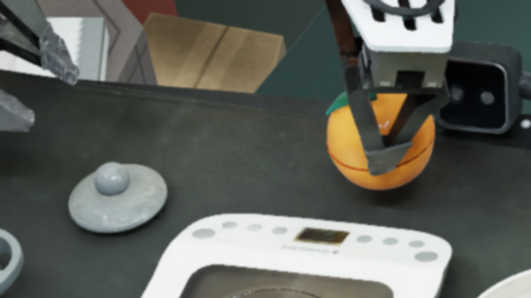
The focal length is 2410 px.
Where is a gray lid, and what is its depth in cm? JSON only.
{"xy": [123, 201], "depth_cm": 135.7}
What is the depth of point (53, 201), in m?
1.388
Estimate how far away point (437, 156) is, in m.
1.370
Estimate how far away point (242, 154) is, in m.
1.396
